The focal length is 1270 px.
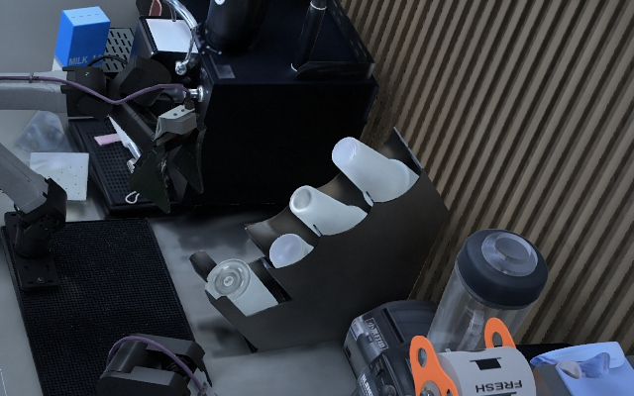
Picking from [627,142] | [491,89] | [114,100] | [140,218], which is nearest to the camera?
[627,142]

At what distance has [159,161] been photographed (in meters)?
2.113

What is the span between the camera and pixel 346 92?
2.503 metres

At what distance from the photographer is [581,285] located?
6.823ft

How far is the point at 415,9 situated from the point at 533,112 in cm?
45.8

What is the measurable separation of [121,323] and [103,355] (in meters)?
0.088

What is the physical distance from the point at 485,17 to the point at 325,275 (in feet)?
1.796

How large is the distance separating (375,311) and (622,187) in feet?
1.970

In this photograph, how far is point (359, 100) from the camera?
99.59 inches

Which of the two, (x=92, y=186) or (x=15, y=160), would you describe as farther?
(x=92, y=186)

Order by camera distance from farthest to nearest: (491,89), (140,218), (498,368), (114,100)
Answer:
1. (140,218)
2. (491,89)
3. (114,100)
4. (498,368)

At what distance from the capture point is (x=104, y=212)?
2.545 metres

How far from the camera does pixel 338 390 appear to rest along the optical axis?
7.736ft

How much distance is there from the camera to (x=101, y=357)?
2.253 meters

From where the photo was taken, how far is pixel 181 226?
8.450ft

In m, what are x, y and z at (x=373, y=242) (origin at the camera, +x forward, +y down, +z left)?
(2.273, 0.079, -0.102)

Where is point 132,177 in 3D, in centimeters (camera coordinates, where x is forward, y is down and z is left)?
(214.1, -3.4, 31.1)

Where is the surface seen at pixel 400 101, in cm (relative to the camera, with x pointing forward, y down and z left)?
(258.9, -19.7, -17.1)

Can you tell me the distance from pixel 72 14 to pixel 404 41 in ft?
2.309

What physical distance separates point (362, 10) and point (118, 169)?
24.44 inches

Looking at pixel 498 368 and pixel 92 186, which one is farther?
pixel 92 186

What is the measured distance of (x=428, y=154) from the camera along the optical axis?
8.170 ft
